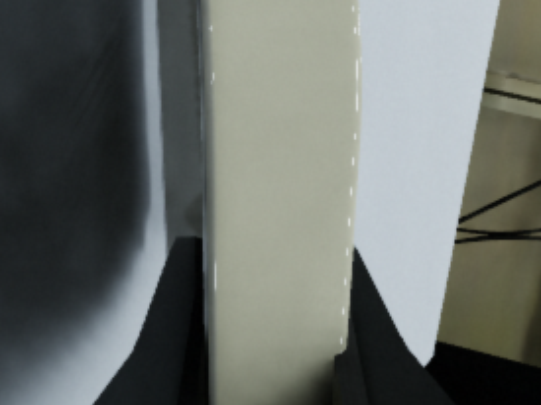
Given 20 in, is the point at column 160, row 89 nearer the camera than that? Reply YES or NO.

YES

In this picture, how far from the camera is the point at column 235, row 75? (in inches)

about 4.4 in

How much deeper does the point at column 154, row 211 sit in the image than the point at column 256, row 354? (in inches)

about 6.5 in

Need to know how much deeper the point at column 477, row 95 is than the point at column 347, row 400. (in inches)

about 19.2 in

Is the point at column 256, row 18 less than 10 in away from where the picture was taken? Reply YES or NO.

YES

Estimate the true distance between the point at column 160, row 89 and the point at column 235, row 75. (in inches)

about 6.4 in

